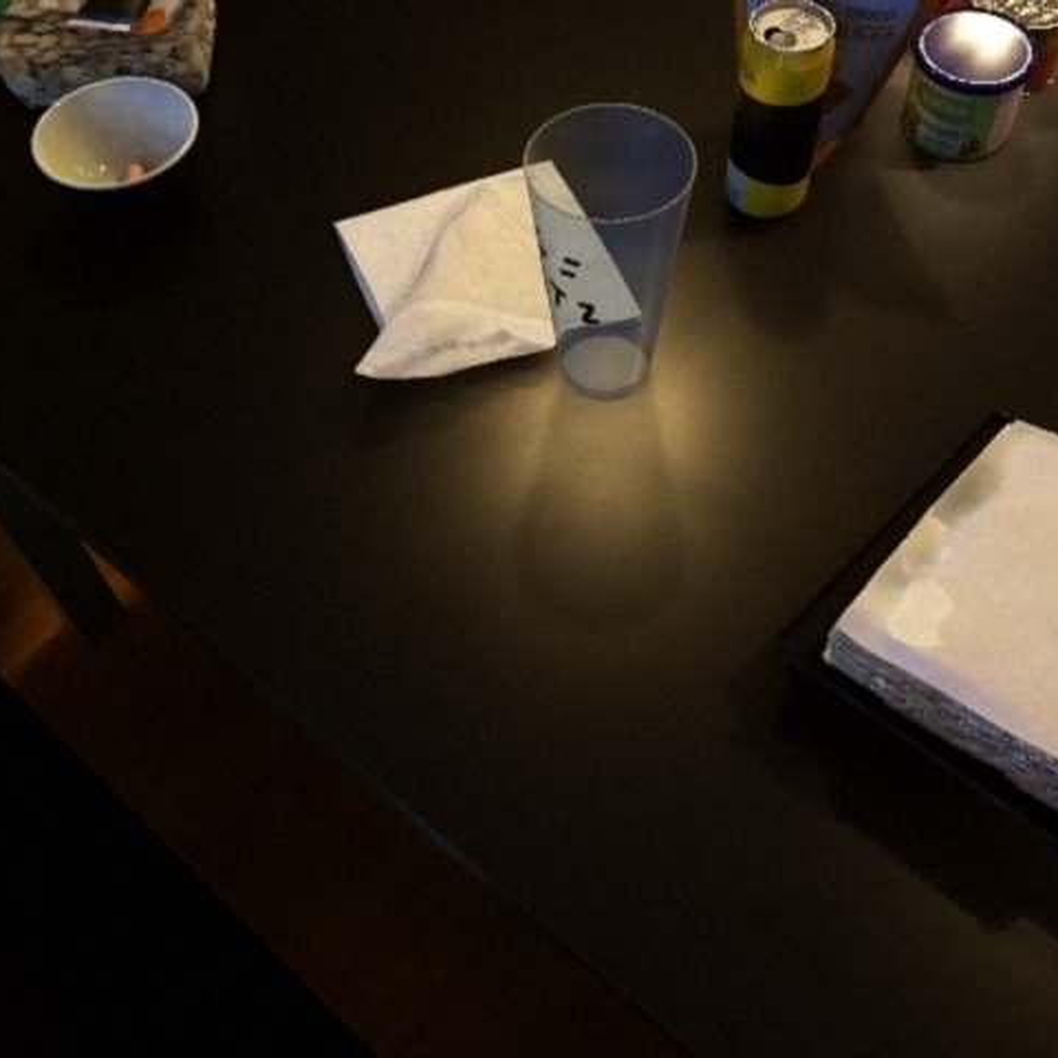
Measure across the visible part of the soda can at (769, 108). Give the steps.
Real span ≈ 5.5 cm
Edges: (736, 102), (819, 119)
Span in the image = √((819 − 736)² + (119 − 102)²) = 85 px
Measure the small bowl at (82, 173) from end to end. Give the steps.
Real span ≈ 11.3 cm
Edges: (33, 153), (202, 153)
Span in the image = 202 − 33 = 169 px
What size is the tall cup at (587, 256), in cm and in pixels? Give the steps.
Real span ≈ 16.5 cm
Edges: (562, 367), (623, 103)
Span in the image = √((623 − 562)² + (367 − 103)²) = 271 px
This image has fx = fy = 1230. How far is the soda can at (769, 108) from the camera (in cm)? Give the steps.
Depth = focal length × real span ÷ span in the image = 1230 × 5.5 ÷ 85 = 79.6 cm
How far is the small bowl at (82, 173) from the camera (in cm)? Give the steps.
Depth = focal length × real span ÷ span in the image = 1230 × 11.3 ÷ 169 = 82.2 cm
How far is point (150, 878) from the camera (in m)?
0.919
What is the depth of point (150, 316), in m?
0.838
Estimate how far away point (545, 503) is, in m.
0.749
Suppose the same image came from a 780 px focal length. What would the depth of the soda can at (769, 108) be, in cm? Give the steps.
Depth = focal length × real span ÷ span in the image = 780 × 5.5 ÷ 85 = 50.5 cm
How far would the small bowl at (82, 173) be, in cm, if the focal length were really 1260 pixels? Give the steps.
Depth = focal length × real span ÷ span in the image = 1260 × 11.3 ÷ 169 = 84.2 cm
